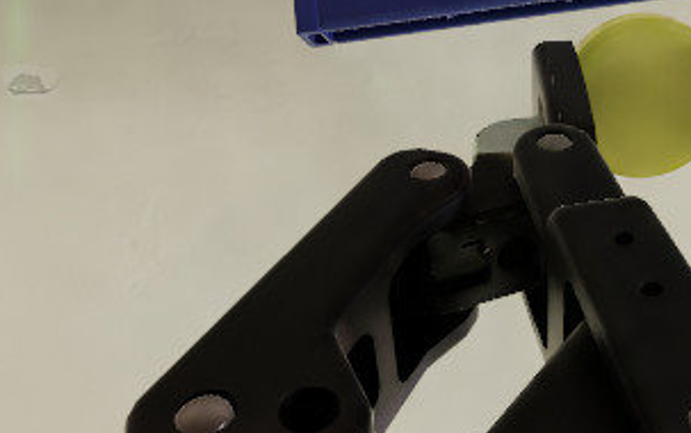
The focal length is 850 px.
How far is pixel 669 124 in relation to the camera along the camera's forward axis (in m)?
0.16

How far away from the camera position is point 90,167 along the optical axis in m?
0.35

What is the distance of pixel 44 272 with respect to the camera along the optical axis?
0.34m

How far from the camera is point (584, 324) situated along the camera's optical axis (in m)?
0.09

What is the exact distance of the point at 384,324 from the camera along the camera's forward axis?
10.6 cm

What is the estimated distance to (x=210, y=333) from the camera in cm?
9.5

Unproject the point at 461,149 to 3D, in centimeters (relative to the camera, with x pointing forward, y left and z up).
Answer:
(38.8, -5.4, 3.1)

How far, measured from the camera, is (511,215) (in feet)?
0.39

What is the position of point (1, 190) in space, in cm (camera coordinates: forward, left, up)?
(34.4, 12.6, 1.1)

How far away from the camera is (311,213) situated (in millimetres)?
369

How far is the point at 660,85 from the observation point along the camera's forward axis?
6.11 inches

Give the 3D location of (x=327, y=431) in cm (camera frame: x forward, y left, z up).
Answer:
(8.1, 0.1, -1.9)

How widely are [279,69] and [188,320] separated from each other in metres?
0.11

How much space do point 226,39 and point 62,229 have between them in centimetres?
9.9
